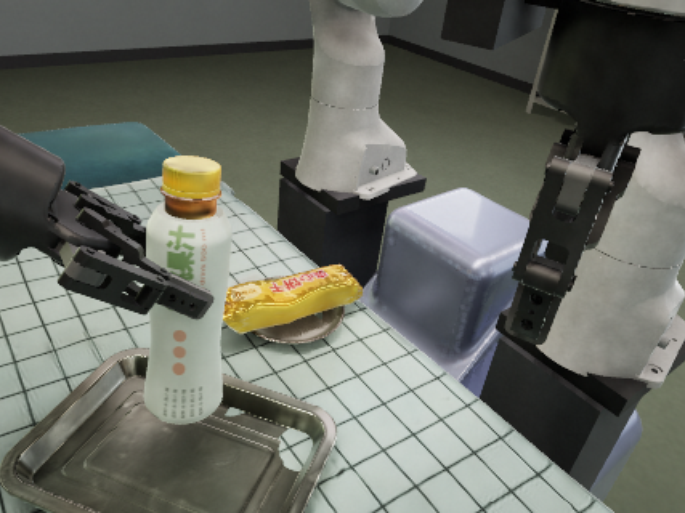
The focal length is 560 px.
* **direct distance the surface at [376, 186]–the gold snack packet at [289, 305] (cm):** 39.6
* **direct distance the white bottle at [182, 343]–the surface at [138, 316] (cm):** 25.6
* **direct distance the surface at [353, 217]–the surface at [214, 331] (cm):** 55.9
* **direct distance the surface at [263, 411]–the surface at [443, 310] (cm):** 38.6
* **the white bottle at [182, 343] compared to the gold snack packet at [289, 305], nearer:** white bottle
